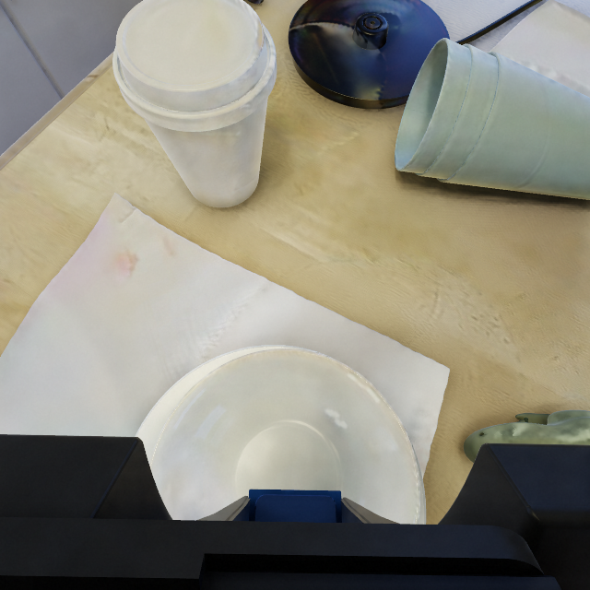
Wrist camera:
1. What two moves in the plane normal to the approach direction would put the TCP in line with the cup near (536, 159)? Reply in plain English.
161 millimeters to the right and 104 millimeters up in the gripper's own frame.
